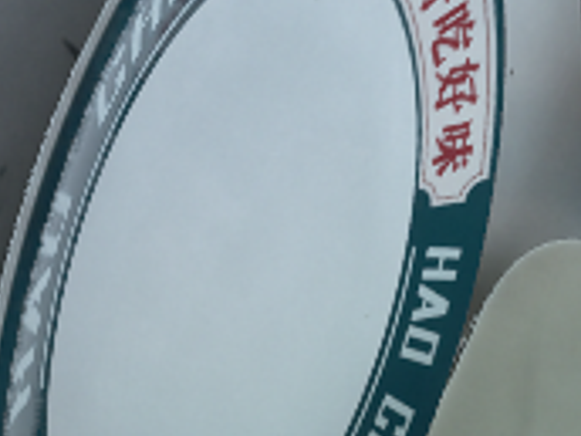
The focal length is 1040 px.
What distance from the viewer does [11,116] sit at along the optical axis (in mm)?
137

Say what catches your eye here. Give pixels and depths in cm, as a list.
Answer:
- green rimmed white plate [248, 417]: 20.8 cm

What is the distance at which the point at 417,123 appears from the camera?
0.24 meters

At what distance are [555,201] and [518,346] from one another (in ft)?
0.35

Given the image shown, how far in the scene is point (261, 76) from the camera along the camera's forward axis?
182mm

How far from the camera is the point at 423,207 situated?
0.843 ft

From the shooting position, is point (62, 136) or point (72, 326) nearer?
point (62, 136)

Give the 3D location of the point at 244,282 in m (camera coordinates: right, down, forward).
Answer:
(-0.009, 0.012, 0.193)

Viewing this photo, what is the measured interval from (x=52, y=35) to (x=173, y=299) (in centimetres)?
5.2

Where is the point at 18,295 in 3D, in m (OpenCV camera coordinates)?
(-0.031, 0.009, 0.115)

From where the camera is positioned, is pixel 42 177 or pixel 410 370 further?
pixel 410 370

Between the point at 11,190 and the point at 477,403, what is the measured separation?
208mm

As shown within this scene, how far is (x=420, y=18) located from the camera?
0.23 metres

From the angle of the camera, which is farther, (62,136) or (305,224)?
(305,224)

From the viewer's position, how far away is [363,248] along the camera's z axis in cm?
24.1

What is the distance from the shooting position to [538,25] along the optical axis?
337 millimetres

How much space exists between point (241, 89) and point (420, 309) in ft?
0.35

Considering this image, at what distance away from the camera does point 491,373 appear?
32.1 centimetres
